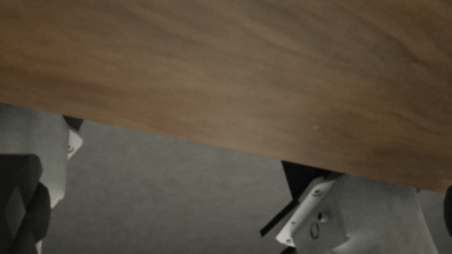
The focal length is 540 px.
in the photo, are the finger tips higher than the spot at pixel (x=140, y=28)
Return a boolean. false
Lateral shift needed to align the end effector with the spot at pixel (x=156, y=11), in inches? left: 2.1 in
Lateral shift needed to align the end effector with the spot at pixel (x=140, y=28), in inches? left: 2.6 in
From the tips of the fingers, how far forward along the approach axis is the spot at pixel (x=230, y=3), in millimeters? 282 mm
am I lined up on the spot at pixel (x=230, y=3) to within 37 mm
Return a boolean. false
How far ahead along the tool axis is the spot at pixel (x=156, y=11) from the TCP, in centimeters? 27.3 cm
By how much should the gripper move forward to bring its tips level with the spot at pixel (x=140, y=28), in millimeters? 274 mm
